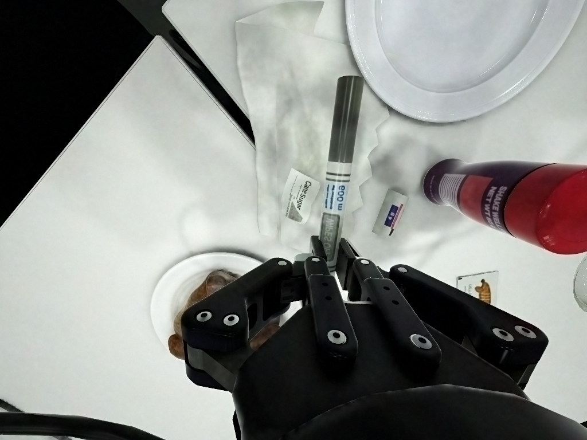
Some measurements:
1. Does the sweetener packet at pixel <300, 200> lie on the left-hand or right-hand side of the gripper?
left
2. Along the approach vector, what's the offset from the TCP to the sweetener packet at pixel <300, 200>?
7.3 cm
